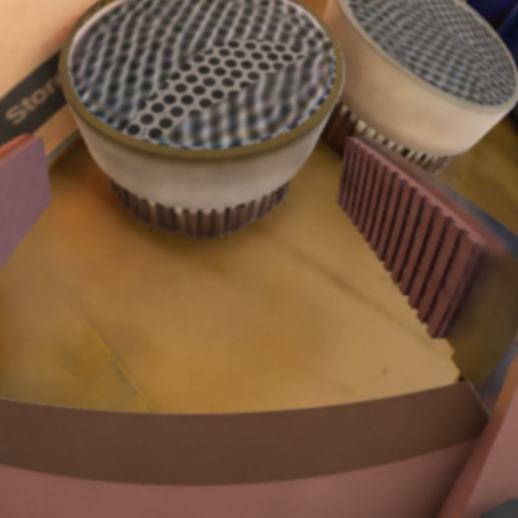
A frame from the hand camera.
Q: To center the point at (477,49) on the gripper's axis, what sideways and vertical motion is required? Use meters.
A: 0.108 m right, 0.042 m up.
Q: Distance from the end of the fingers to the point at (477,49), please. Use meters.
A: 0.117 m.
